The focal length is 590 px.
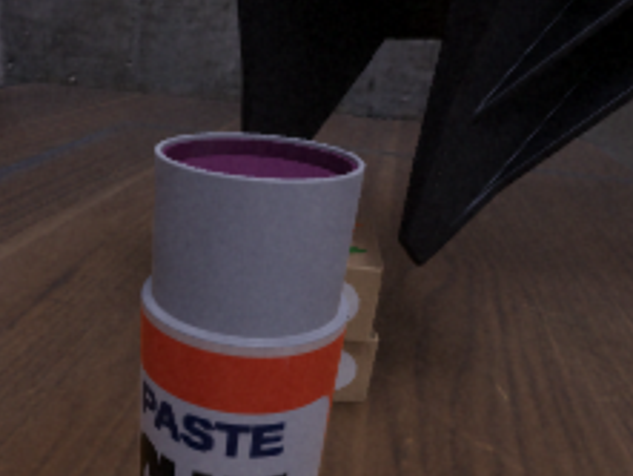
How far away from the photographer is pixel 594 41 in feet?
0.575

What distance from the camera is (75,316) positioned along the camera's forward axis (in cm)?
21.9

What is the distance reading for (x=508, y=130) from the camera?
0.547 feet

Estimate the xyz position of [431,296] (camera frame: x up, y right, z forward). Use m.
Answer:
(-0.029, 0.049, 0.287)

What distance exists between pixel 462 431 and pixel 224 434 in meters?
0.139

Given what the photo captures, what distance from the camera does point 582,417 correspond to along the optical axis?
0.687 feet

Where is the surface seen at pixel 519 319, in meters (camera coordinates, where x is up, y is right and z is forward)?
(-0.038, 0.084, 0.276)

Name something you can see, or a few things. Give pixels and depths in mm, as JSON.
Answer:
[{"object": "glue stick", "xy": [259, 362], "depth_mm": 65}]

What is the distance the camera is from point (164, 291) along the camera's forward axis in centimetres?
6.7

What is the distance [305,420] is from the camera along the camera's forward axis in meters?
0.071

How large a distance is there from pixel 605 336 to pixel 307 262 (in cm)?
24.2

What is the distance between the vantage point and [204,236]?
0.202ft

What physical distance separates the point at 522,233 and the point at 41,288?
0.290 meters

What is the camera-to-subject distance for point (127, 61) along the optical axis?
0.836 metres
